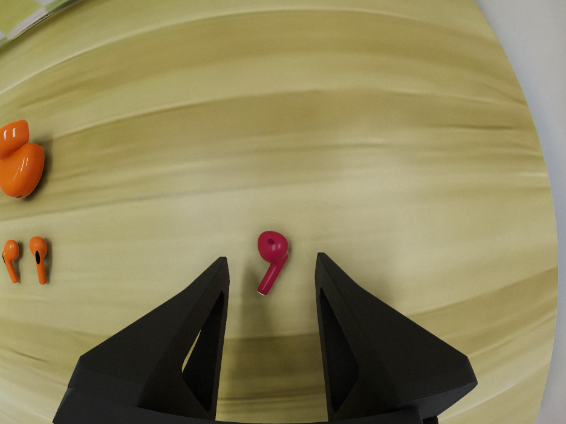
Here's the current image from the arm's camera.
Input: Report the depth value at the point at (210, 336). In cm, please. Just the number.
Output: 9.3
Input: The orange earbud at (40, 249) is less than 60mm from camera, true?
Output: no
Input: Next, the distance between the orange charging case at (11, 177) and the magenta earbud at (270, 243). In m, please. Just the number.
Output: 0.188
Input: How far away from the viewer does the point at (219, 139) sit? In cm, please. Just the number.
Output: 15.1
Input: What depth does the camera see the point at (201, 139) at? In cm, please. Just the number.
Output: 15.1
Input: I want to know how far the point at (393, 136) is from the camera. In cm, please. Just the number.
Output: 15.5
